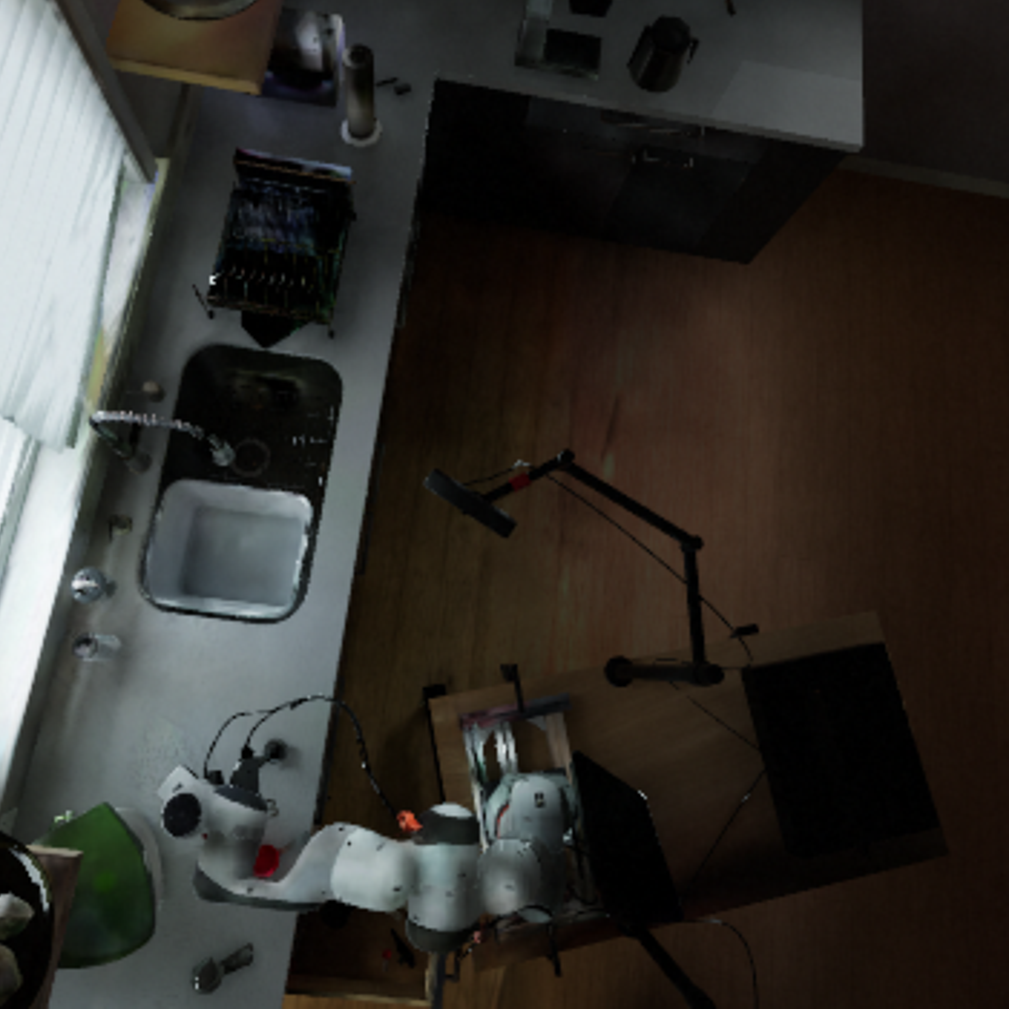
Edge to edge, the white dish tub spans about 1.3 ft.
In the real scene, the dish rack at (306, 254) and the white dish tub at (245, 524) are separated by 2.4 ft, point to point.
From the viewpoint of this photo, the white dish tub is 7.2 ft away.
